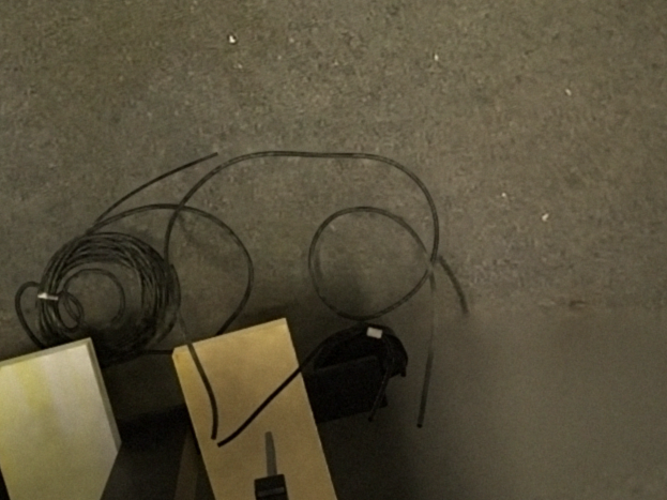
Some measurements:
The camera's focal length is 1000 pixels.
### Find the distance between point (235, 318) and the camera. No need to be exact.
51 inches

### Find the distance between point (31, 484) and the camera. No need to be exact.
46 inches

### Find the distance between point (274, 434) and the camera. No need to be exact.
47 inches

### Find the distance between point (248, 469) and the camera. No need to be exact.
47 inches

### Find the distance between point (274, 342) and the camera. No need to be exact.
46 inches

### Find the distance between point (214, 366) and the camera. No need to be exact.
46 inches

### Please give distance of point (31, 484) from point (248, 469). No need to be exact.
10 inches

